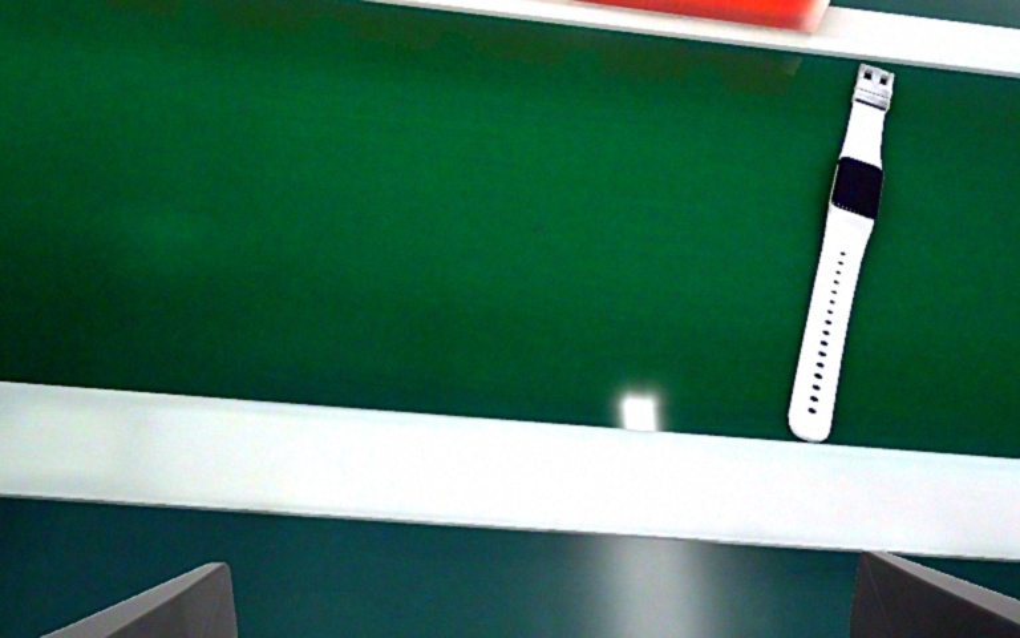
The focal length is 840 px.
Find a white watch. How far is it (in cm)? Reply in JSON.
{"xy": [812, 400], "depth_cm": 35.7}
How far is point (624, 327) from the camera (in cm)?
37.3
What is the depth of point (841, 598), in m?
0.310
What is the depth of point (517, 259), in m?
0.388
